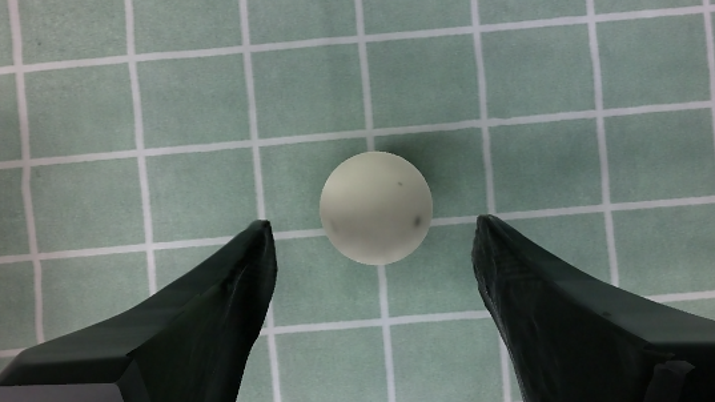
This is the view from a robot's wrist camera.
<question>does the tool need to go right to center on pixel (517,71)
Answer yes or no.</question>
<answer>Yes.</answer>
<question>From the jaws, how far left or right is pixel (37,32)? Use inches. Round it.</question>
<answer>6 inches to the left.</answer>
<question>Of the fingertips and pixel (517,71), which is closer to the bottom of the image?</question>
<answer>The fingertips.</answer>
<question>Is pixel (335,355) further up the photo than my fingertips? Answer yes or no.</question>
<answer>No.</answer>
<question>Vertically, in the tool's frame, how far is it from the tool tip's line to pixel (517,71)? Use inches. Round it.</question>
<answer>2 inches up.</answer>
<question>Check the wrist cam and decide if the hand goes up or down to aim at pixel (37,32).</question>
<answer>Up.</answer>
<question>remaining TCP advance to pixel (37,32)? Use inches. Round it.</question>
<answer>2 inches.</answer>
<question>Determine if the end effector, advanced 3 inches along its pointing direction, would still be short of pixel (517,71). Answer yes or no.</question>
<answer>No.</answer>
